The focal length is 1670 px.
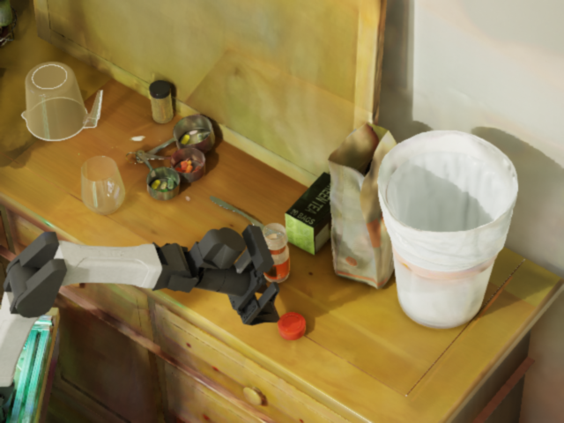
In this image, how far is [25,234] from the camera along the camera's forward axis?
3538mm

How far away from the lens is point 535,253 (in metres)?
3.250

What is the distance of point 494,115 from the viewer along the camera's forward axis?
10.066 feet

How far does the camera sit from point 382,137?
3158 millimetres

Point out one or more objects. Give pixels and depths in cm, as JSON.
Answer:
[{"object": "upturned translucent plastic jug", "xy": [56, 114], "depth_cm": 344.8}, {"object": "white bin", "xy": [428, 202], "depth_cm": 311.5}, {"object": "clear glass", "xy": [100, 192], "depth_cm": 328.0}]

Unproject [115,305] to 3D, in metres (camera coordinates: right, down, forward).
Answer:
(-0.347, 0.195, 3.472)

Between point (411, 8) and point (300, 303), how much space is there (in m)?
0.601

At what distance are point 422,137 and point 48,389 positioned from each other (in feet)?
2.913

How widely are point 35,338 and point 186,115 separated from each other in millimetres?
597

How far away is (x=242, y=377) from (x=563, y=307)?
648mm

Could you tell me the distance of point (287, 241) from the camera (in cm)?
329.3

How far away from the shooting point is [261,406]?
10.872 feet

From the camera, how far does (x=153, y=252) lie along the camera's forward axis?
9.562 ft

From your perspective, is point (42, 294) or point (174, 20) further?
point (174, 20)

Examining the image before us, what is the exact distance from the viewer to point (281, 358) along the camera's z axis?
3.106 meters

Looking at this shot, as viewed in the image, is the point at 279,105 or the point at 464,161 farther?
the point at 279,105

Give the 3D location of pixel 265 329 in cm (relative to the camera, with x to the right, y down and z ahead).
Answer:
(-3.1, 22.2, 315.2)

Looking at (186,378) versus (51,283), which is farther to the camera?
(186,378)
